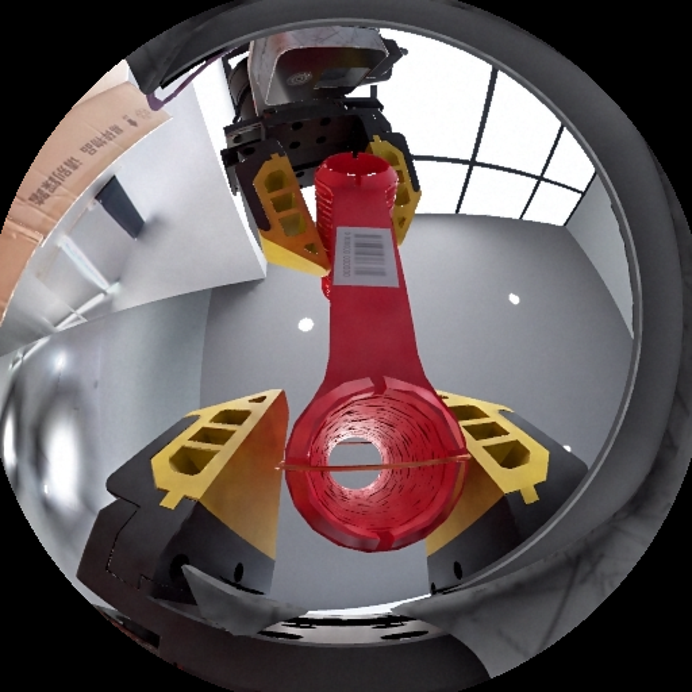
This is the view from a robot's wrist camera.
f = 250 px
[request] which is nearer, the spot at pixel (288, 549) or the spot at pixel (538, 423)
Return JSON.
[reply] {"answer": "spot at pixel (288, 549)"}
[request] which is nearer, the spot at pixel (252, 257) or the spot at pixel (269, 529)
Return JSON.
[reply] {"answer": "spot at pixel (269, 529)"}
[request] which is nearer, the spot at pixel (452, 385) or the spot at pixel (245, 168)
Return JSON.
[reply] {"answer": "spot at pixel (245, 168)"}
[request] Please report the distance between the lens and the spot at pixel (303, 333). Use centimetres. Roughly is fine. Return JSON.
[reply] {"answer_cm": 167}
[request] Report the point-to-point distance between the spot at pixel (288, 549) and the spot at pixel (269, 529). Use centimetres. Roughly is fine. Return JSON.
[reply] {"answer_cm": 154}
